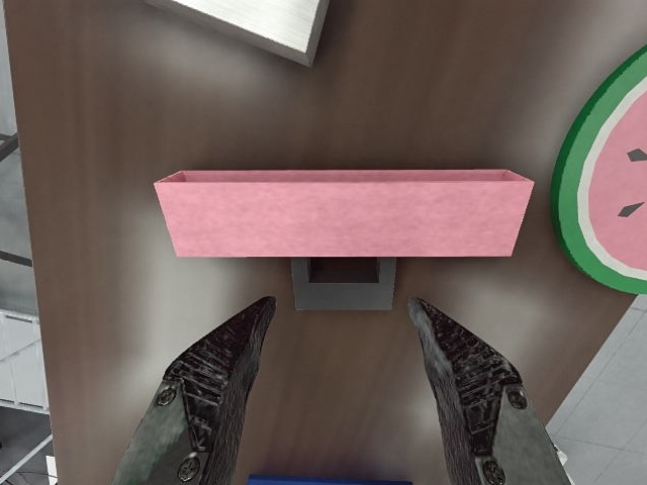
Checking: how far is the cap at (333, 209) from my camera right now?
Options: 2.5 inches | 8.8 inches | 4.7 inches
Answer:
4.7 inches
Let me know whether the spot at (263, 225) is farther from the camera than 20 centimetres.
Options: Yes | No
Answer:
No
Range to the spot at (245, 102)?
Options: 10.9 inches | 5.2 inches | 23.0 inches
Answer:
5.2 inches
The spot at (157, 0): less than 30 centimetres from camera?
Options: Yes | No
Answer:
Yes
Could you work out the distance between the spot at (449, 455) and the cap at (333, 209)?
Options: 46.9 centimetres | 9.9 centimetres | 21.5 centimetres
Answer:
9.9 centimetres
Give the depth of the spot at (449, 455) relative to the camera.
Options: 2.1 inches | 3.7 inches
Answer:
3.7 inches
